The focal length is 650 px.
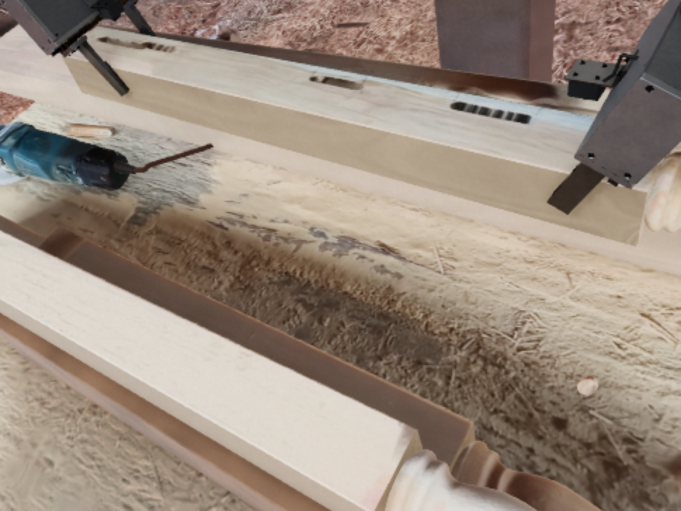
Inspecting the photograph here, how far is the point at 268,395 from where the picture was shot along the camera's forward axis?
51.0 cm

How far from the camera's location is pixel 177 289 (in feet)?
2.28

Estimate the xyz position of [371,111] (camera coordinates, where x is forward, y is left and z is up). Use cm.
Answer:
(64.6, -3.0, 14.3)

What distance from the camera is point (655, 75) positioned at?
0.40 meters

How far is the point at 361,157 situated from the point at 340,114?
0.05 m

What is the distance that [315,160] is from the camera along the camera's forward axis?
2.797ft

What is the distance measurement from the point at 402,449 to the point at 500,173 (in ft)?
0.85

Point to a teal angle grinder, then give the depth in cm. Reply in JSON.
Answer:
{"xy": [72, 159], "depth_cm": 91.5}

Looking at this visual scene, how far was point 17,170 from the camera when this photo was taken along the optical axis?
96.2 cm

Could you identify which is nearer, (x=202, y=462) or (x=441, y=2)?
(x=202, y=462)

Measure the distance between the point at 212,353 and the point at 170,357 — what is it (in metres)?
0.04

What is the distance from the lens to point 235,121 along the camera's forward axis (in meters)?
0.75

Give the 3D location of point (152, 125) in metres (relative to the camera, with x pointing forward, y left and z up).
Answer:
(1.006, 0.300, 0.207)

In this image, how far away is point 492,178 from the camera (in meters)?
0.60

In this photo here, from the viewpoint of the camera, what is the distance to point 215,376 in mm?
530

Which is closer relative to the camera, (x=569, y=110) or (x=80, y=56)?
(x=569, y=110)

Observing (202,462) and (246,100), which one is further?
(246,100)

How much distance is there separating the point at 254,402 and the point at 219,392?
0.106 feet
